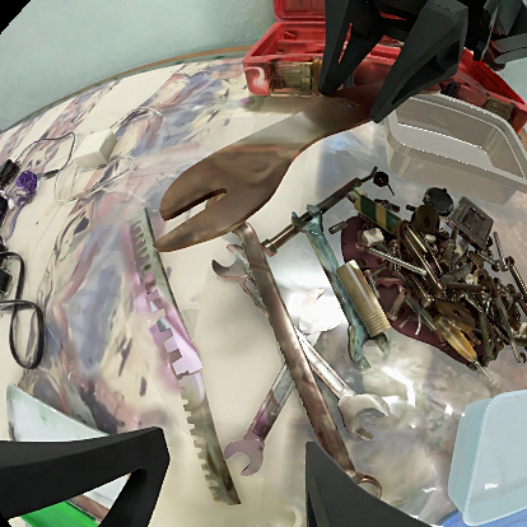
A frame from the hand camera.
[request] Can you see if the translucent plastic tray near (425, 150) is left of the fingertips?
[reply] no
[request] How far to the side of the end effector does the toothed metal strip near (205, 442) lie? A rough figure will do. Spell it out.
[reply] five centimetres to the left
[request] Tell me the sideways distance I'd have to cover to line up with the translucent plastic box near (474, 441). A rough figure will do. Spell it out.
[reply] fourteen centimetres to the right
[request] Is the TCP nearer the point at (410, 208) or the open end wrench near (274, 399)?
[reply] the open end wrench near (274, 399)
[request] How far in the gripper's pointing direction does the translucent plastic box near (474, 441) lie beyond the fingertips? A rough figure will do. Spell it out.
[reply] six centimetres
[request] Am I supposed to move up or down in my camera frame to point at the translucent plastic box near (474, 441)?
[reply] down
